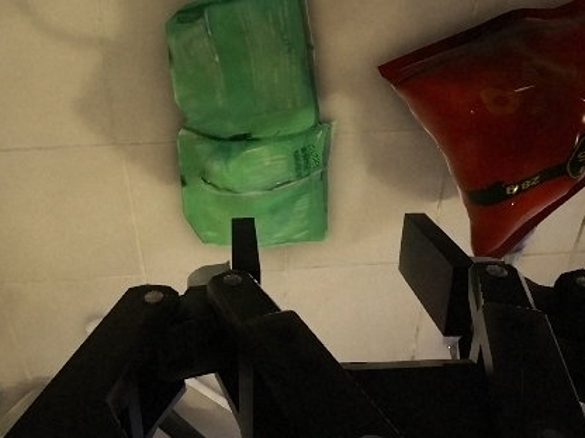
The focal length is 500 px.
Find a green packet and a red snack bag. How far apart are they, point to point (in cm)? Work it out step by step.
Green packet: pixel (277, 170), depth ≈ 32.2 cm
Red snack bag: pixel (499, 86), depth ≈ 26.2 cm
Gap across the image ≈ 11.9 cm
Depth gap = 32.2 − 26.2 = 6.0 cm
Total distance = √(gap across the image² + depth gap²) = √(11.9² + 6.0²) = 13.3 cm
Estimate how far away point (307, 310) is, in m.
0.409
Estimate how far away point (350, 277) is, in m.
0.393
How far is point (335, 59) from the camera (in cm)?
30.8
